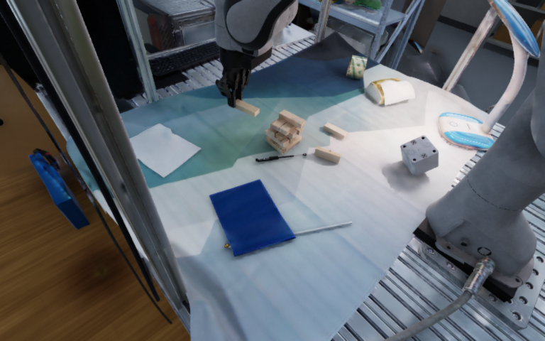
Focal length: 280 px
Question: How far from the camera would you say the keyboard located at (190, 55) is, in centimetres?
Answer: Approx. 114.0 cm.

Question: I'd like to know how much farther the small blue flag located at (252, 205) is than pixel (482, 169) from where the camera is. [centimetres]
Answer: Approx. 16.2 cm.

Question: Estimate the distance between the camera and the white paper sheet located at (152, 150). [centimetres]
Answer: Approx. 77.9 cm.

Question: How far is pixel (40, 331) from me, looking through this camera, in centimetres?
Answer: Approx. 110.1 cm.

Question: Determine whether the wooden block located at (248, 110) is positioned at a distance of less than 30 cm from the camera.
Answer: No.

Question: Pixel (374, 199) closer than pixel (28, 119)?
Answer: Yes.

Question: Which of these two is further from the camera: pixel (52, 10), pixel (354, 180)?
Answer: Pixel (354, 180).

